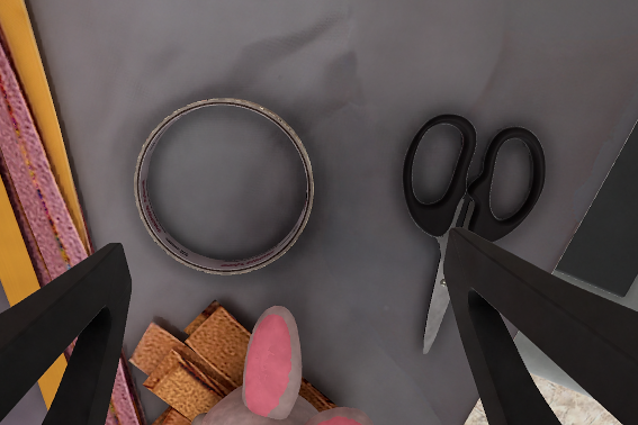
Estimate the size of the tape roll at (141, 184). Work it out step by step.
True size ≈ 8.1 cm
Edges: (134, 186), (313, 186)
Size in pixels = 313 - 134 = 179 px
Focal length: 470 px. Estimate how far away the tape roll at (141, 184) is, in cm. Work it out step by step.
Distance = focal length × true size / size in pixels = 470 × 8.1 / 179 = 21.3 cm
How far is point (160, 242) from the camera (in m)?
0.214
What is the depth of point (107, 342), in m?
0.099
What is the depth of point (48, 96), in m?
0.212
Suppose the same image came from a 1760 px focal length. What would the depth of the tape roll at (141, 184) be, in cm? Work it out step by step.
Distance = focal length × true size / size in pixels = 1760 × 8.1 / 179 = 79.6 cm
